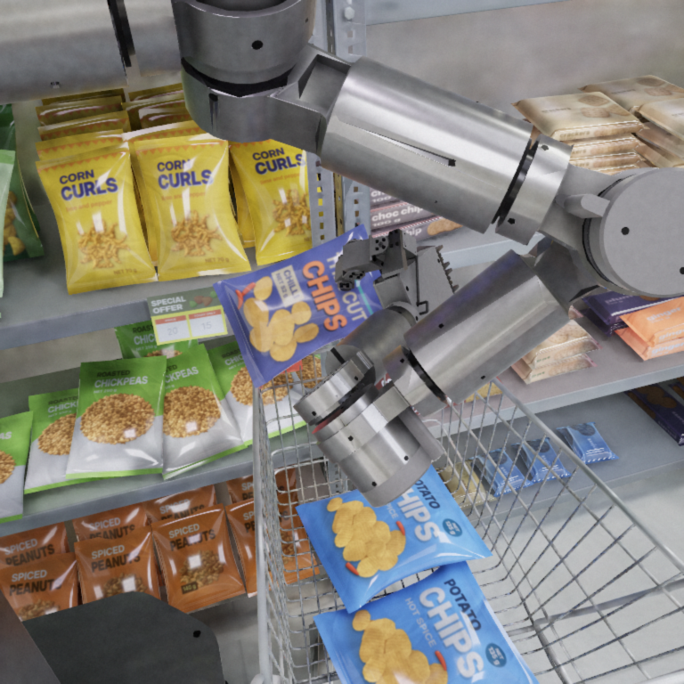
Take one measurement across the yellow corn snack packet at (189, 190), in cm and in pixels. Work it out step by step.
Actual span: about 20.1 cm
Opposite edges: (180, 137), (204, 275)
Span in the image = sqrt((204 - 180)^2 + (275 - 137)^2) = 140 px
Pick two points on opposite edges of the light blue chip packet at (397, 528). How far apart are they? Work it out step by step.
Actual span: about 23.0 cm
Opposite edges: (320, 560), (458, 505)
Span in the image = sqrt((458 - 320)^2 + (560 - 505)^2) = 149 px
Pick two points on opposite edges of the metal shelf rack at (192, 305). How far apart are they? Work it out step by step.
Actual span: about 7.4 cm
Opposite edges: (182, 291), (190, 339)
Span in the image = sqrt((190 - 182)^2 + (339 - 291)^2) = 49 px
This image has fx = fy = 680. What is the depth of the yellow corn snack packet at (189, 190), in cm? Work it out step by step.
Distance = focal length * actual span / span in the image = 680 * 20.1 / 140 = 97.6 cm
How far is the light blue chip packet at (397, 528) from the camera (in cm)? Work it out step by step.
Distance = focal length * actual span / span in the image = 680 * 23.0 / 149 = 105.0 cm
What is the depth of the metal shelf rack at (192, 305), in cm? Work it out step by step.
Distance = focal length * actual span / span in the image = 680 * 7.4 / 49 = 102.7 cm
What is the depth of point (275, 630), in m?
1.483
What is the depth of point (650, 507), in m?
1.692
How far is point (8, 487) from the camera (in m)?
1.127
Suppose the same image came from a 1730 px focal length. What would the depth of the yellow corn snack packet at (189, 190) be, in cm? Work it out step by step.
Distance = focal length * actual span / span in the image = 1730 * 20.1 / 140 = 248.4 cm
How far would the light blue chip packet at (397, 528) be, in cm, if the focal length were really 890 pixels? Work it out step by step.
Distance = focal length * actual span / span in the image = 890 * 23.0 / 149 = 137.4 cm
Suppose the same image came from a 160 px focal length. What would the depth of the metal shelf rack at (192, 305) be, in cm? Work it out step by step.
Distance = focal length * actual span / span in the image = 160 * 7.4 / 49 = 24.2 cm
